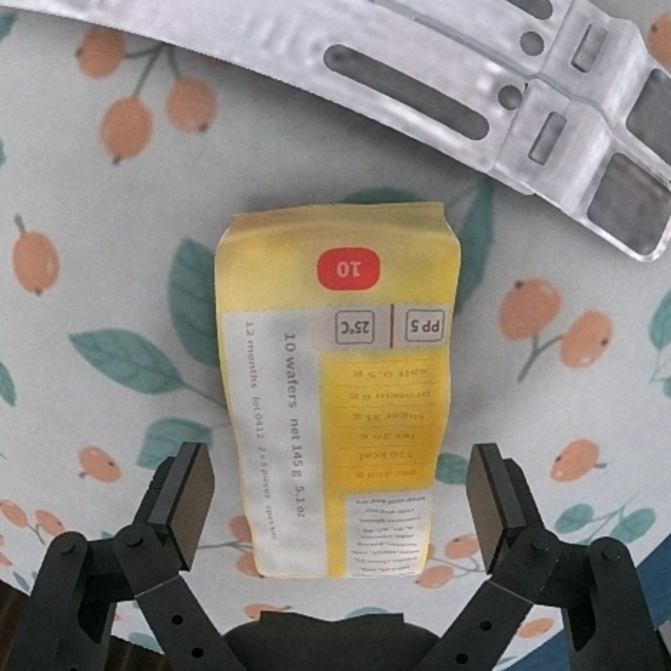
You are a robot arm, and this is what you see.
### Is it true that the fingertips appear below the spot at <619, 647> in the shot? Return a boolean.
False

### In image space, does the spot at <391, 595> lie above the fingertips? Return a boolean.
False

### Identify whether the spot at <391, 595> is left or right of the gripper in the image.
Right

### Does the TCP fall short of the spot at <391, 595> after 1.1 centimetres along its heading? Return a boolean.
True

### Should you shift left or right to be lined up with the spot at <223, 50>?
Left

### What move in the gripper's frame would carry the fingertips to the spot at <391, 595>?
2.6 centimetres to the right, 13.1 centimetres down, 2.2 centimetres forward

